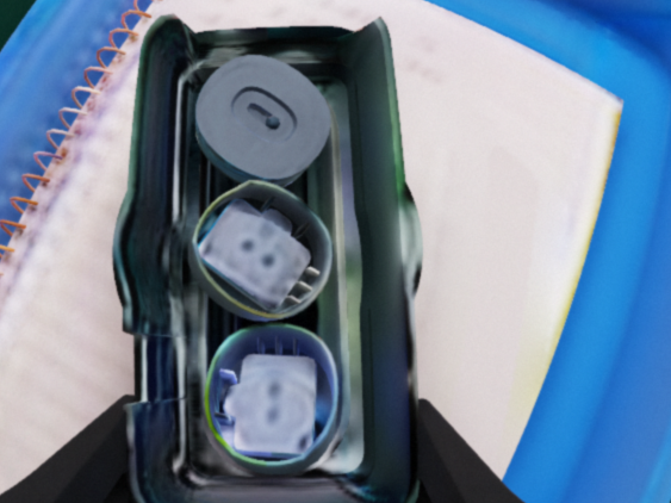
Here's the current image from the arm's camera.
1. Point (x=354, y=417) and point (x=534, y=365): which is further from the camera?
point (x=534, y=365)
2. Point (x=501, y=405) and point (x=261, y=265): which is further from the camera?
point (x=501, y=405)
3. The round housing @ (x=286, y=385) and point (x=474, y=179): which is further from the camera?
point (x=474, y=179)
